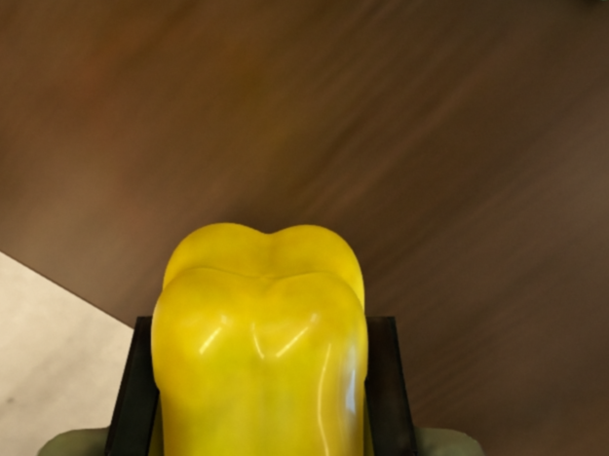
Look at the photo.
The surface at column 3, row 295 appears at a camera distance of 111.2 cm.
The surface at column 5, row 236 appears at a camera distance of 19.5 cm.
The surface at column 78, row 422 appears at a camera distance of 128.2 cm.
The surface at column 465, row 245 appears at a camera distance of 20.2 cm.
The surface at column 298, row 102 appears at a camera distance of 17.6 cm.
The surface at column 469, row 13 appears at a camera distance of 16.6 cm.
